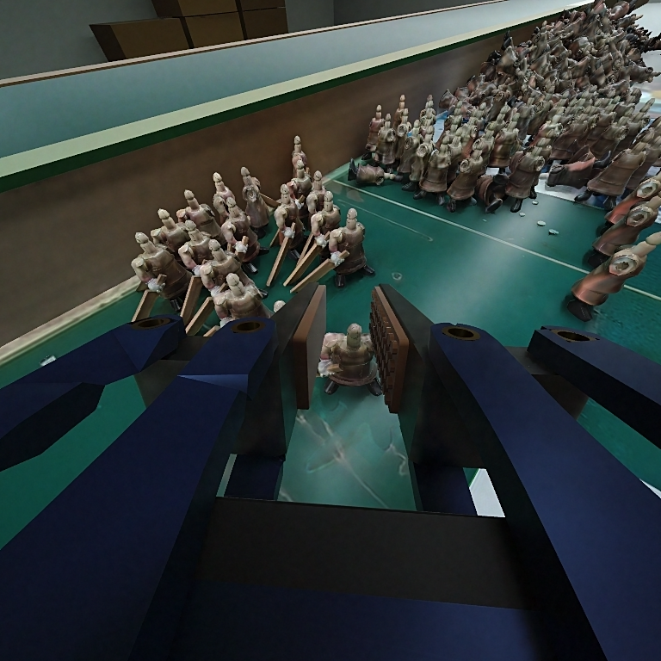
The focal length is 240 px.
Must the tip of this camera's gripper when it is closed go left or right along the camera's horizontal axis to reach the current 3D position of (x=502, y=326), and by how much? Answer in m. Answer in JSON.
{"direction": "right", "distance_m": 0.121}

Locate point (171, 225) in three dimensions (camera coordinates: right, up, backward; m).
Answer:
(-0.123, 0.082, -0.185)

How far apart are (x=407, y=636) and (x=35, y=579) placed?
20 millimetres

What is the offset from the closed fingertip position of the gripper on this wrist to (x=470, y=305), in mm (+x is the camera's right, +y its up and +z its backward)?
(105, 11, -90)

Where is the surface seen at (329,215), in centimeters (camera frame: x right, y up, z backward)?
(-0.1, 9.3, -19.2)

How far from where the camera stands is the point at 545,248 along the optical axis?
0.228 metres

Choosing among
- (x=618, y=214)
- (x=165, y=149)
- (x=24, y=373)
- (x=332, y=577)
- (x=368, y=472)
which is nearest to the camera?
(x=332, y=577)

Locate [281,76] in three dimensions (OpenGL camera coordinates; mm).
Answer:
(-62, 327, -306)

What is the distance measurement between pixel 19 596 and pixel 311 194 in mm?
239

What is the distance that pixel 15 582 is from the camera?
1.2 cm

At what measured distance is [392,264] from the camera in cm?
22.3

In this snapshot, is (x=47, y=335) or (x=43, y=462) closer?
(x=43, y=462)

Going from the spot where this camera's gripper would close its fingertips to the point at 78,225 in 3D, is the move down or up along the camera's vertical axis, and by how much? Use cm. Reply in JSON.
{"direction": "up", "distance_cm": 7.1}

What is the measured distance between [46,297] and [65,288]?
0.013 meters

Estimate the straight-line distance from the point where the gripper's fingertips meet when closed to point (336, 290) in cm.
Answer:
10.8

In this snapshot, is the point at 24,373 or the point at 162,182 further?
the point at 162,182

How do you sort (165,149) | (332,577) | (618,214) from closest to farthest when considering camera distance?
(332,577) < (165,149) < (618,214)

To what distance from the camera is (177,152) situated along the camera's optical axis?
8.02 inches

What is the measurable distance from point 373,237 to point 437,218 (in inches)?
3.20

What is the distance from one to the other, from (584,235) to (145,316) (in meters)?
0.405

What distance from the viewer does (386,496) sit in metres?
0.122

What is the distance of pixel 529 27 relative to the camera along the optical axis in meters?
0.568

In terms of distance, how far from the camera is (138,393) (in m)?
0.159

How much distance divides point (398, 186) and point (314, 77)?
154 mm

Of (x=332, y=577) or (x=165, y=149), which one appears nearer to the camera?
(x=332, y=577)

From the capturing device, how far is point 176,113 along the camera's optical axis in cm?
21.3

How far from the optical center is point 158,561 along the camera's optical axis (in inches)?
0.50
